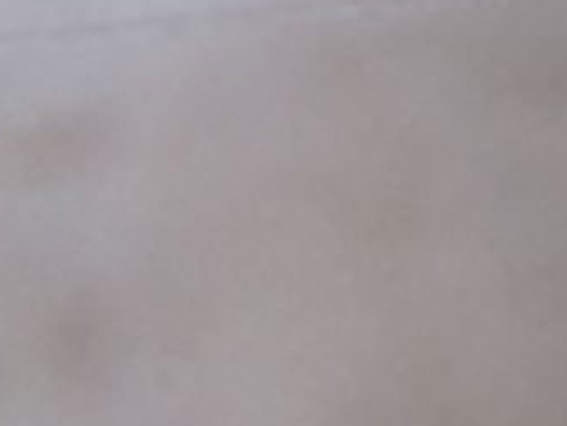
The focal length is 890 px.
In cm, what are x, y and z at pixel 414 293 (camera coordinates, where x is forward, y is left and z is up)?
(15.8, -2.3, -1.4)

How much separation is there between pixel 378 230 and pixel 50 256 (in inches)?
2.30

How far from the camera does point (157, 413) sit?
15.6 centimetres

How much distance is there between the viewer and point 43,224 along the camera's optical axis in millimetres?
158

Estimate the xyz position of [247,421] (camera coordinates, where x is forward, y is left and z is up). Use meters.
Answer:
(0.156, 0.006, -0.036)

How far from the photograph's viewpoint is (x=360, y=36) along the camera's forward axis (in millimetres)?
162

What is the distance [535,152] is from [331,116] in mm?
37

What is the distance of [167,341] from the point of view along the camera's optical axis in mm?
157

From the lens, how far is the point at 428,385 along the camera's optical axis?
15.7cm

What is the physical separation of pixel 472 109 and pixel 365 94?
0.019 meters

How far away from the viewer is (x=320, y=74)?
0.161 m

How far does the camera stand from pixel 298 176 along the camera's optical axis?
0.160 m

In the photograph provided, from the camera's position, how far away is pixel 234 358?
157 millimetres

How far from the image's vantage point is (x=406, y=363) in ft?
0.516

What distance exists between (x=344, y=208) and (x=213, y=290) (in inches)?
1.08

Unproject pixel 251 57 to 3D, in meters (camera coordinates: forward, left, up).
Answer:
(0.161, 0.006, 0.028)
